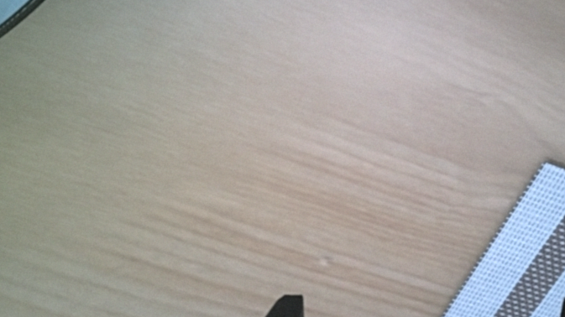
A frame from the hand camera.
the point at (489, 261) observed depth: 21 cm.
the point at (530, 315) observed depth: 23 cm.
the point at (530, 313) camera distance: 23 cm.
the point at (523, 232) camera distance: 21 cm.
